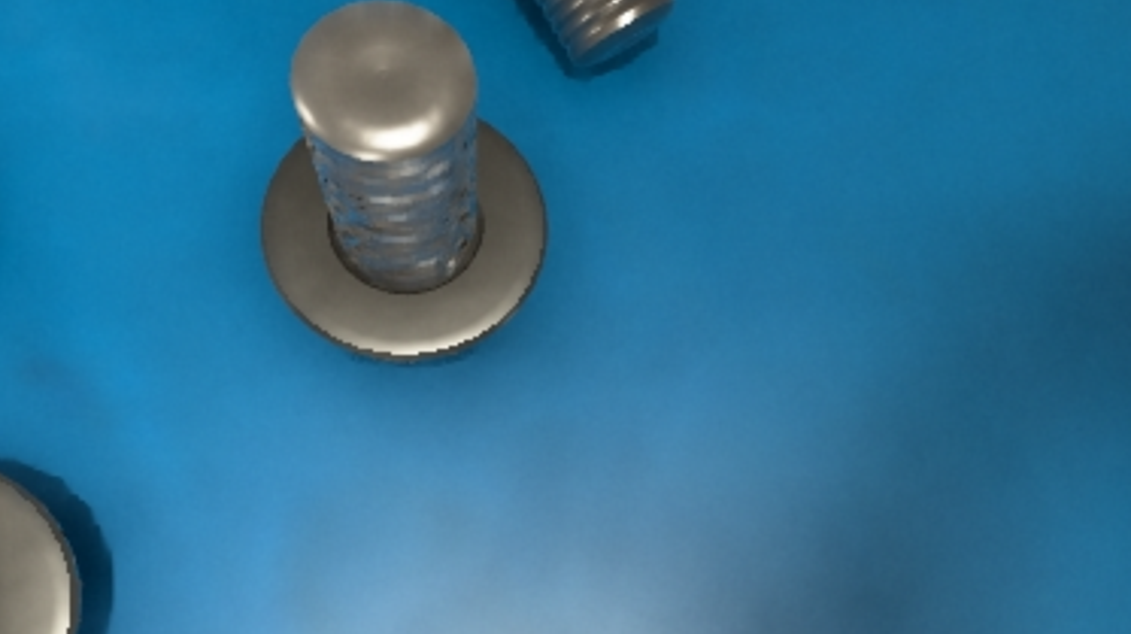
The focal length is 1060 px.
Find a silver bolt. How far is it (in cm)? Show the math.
Pixel: (419, 150)
Edges: (309, 147), (475, 143)
Span in pixels = √((475 - 309)² + (147 - 143)²) = 166 px
True span ≈ 1.5 cm
Distance from the camera = focal length · true span / span in pixels = 1060 · 1.5 / 166 = 9.6 cm
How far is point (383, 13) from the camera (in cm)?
9.4
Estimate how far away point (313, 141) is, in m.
0.09
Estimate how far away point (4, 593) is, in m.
0.11
